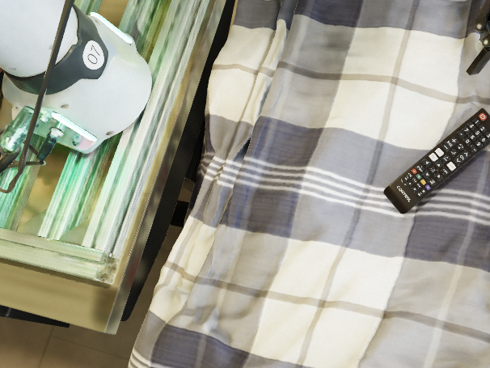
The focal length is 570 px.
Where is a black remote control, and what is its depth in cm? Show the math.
Pixel: (412, 194)
Edges: (432, 148), (453, 173)
Span in pixels = √((453 − 432)² + (173 − 148)²) = 33 px
Physical span ≈ 4.1 cm
Depth = focal length × physical span / span in pixels = 570 × 4.1 / 33 = 70.8 cm
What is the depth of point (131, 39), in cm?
83.2
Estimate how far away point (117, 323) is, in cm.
77.4
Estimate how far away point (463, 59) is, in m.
0.765
